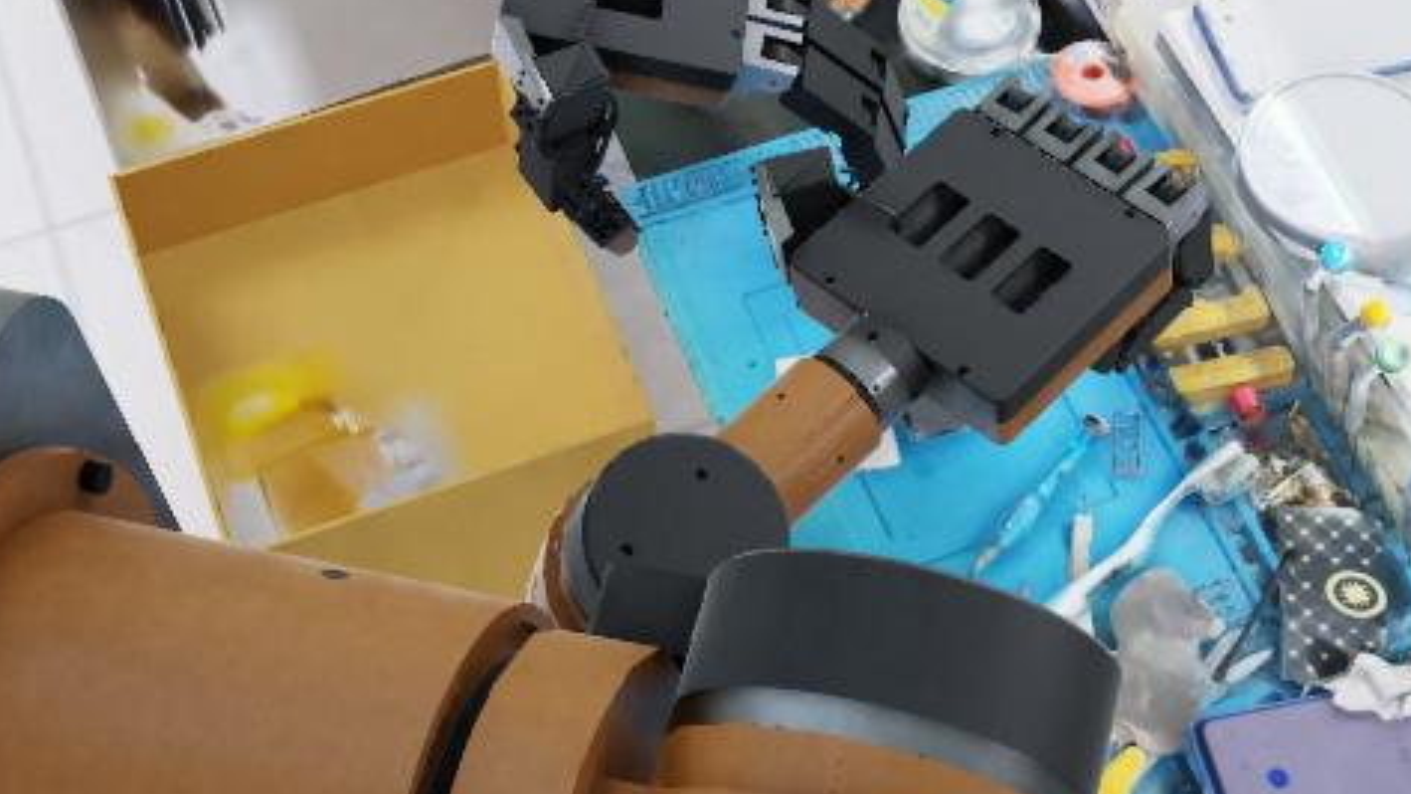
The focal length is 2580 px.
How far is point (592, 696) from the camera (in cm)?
69.3
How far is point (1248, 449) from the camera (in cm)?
134.6
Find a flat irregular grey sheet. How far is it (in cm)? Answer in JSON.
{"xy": [1155, 658], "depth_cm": 126.5}
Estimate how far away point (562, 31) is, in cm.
123.9
